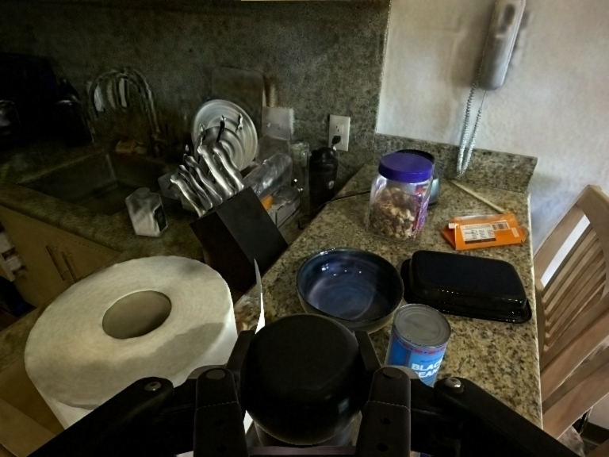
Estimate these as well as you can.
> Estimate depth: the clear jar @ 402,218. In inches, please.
About 30.3 inches.
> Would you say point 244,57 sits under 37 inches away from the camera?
no
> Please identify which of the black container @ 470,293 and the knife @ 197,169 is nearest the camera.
The black container is in front.
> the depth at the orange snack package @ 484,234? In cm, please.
It's 80.3 centimeters away.
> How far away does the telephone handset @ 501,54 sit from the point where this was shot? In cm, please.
Approximately 84.5 centimeters.
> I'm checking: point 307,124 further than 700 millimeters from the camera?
yes
